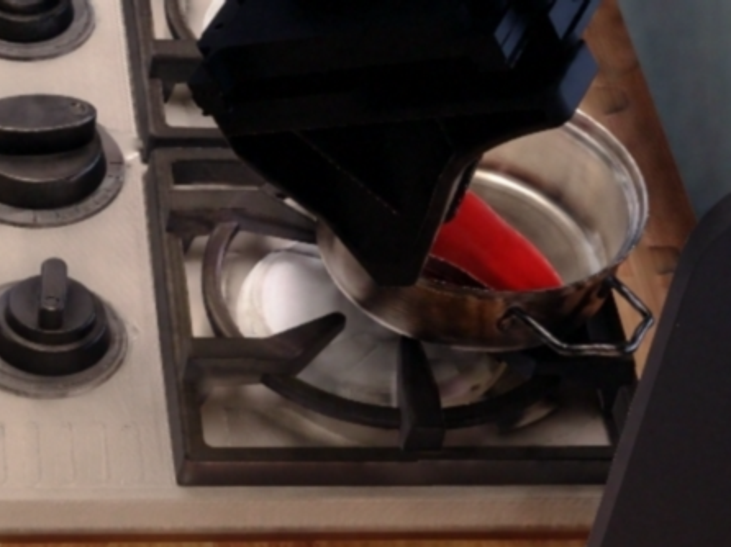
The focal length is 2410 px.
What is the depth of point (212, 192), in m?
0.730
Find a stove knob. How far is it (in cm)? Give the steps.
Position in the image: (28, 339)
Opposite edges: (11, 288), (87, 368)
Apparent span = √((87 − 11)² + (368 − 288)²) = 110 px
Real span ≈ 3.2 cm
Depth = focal length × real span ÷ apparent span = 2410 × 3.2 ÷ 110 = 70.1 cm
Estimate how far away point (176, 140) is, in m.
0.762
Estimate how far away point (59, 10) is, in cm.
80.4
